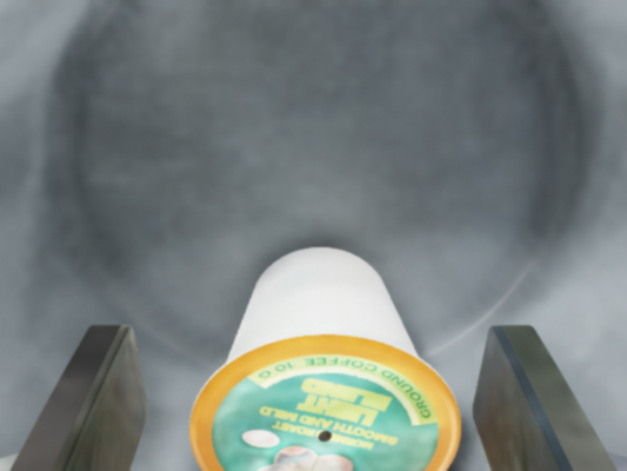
I need the actual distance from the spot at pixel (388, 184) to the spot at pixel (347, 258), not the on-screen one. [centimetres] Just the number.
Answer:
2.0
what is distance of the spot at pixel (388, 184) to the camera
[centimetres] Just the number.
Answer:
12.2
Give the 3D distance separating the spot at pixel (77, 154) and the spot at pixel (8, 120). [centimetres] Just the number.
Answer:
2.5
